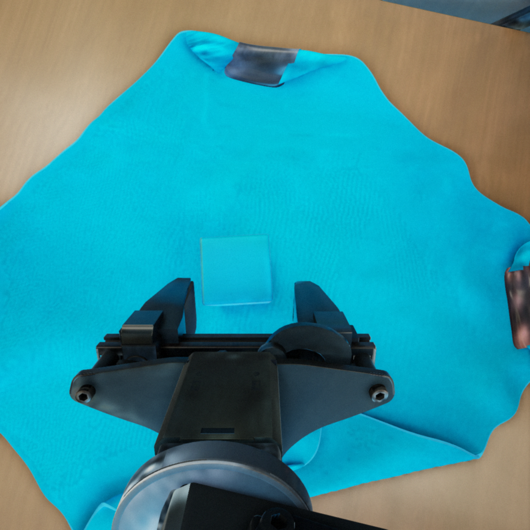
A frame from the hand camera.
Input: Which direction, left or right, aligns the end effector with the point at (505, 401)?
Output: That's right.
Input: Figure out whether the point at (75, 36) lies left or right of the hand.
Output: That's left.
Input: remaining fingertip advance to the point at (505, 401)?
Output: 9mm from the fingertips.
Input: If I'm the end effector, what's the offset to the point at (421, 337) from my fingertips?
Output: Head 101mm right, 34mm down and 27mm forward.
Input: The point at (75, 36): does the gripper go up or down in its camera picture to point straight at it?
Output: Up from the camera's view.
Input: How much more must the gripper move forward for its fingers to be level with the point at (75, 36)?
Output: Close to 108mm.
